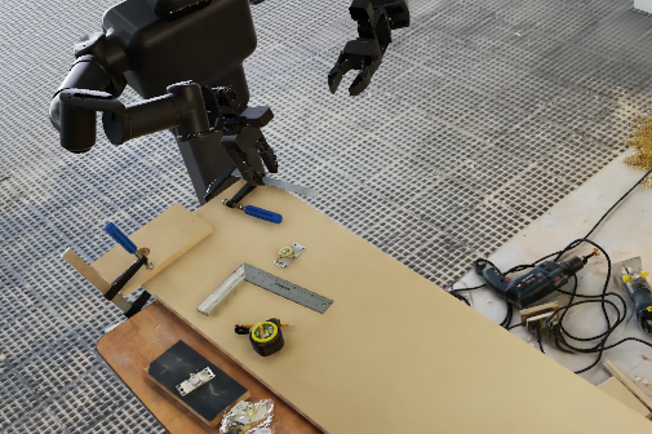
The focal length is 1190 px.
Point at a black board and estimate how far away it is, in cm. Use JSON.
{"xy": [204, 399], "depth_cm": 239.6}
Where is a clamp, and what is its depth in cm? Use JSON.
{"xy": [242, 193], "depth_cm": 284.2}
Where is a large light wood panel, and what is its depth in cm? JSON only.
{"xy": [407, 398], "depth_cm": 232.1}
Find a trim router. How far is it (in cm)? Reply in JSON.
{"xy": [634, 282], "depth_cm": 343.6}
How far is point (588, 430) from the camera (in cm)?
220.1
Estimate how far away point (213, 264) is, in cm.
269.5
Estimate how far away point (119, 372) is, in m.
2.53
